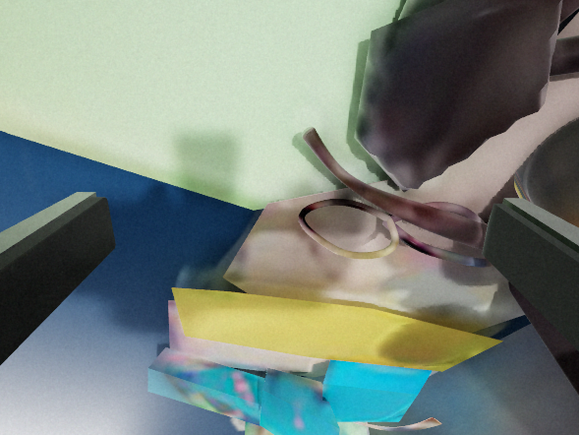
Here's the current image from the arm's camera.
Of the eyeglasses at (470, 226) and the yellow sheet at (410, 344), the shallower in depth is the eyeglasses.
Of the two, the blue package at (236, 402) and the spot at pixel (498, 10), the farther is the blue package at (236, 402).
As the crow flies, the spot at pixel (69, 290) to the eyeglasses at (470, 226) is 177 millimeters.
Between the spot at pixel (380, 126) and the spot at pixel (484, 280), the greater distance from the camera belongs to the spot at pixel (484, 280).
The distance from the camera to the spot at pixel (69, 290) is 67 millimeters.
